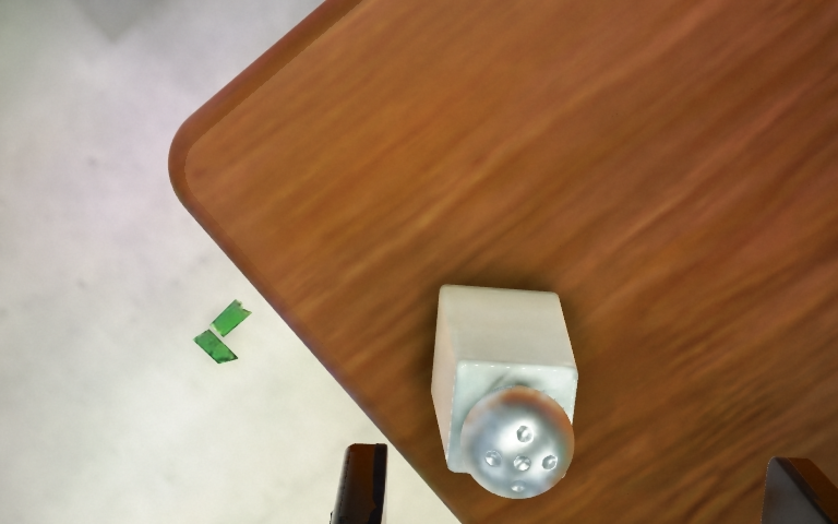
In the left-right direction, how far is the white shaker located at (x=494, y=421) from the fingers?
1.1 cm left
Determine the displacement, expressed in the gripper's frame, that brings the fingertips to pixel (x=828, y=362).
9.5 cm right, 1.6 cm down and 11.3 cm forward
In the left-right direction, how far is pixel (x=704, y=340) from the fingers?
5.7 cm right
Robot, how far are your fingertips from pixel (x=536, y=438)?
About 3.4 cm
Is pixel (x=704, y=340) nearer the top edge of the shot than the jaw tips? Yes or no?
Yes
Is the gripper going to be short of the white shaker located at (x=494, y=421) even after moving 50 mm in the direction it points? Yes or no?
No
